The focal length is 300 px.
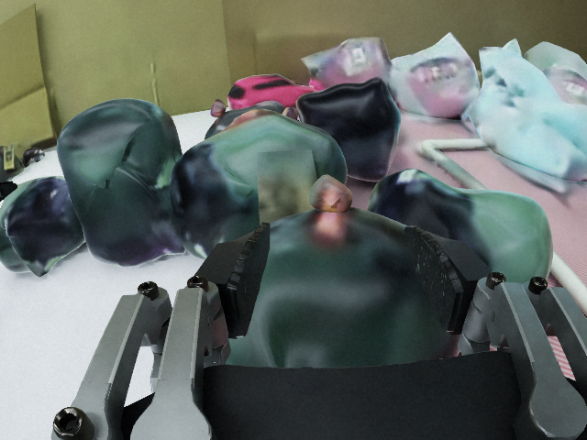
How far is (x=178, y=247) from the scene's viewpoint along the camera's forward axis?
31.1 cm

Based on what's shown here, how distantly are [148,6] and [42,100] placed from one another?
0.520m

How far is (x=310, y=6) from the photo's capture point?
2.639 feet

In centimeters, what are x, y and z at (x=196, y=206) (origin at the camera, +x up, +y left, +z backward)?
(1.3, 9.5, -27.9)

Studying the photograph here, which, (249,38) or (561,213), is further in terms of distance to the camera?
(249,38)

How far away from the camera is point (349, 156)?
38.1 centimetres

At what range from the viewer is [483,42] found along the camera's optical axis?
88.9cm

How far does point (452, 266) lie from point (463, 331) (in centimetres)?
2.0

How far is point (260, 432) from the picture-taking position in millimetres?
34

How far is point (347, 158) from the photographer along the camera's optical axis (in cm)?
38.4

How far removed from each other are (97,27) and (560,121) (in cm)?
136.3

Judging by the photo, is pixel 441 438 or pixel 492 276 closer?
pixel 441 438

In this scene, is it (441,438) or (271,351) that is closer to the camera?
(441,438)

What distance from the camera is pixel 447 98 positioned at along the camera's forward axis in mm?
714

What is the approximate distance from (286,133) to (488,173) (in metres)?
0.416

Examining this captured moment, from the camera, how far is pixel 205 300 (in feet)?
0.202

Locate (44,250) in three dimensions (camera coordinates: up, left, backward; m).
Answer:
(-0.041, 0.332, -0.295)
